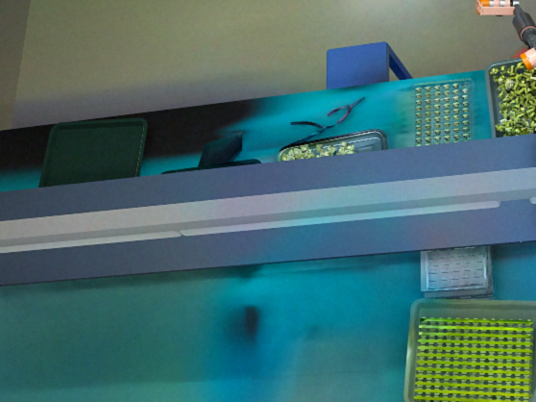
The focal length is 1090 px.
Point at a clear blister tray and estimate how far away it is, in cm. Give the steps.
Pixel: (424, 123)
Edge pixels: (412, 113), (474, 111)
Span in the image = √((474 − 412)² + (113 − 111)²) = 62 px
True span ≈ 20.1 cm
Depth = focal length × true span ÷ span in the image = 1090 × 20.1 ÷ 62 = 353.4 cm
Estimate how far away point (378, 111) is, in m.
3.602
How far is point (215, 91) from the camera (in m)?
4.710
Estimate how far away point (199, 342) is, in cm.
343.9
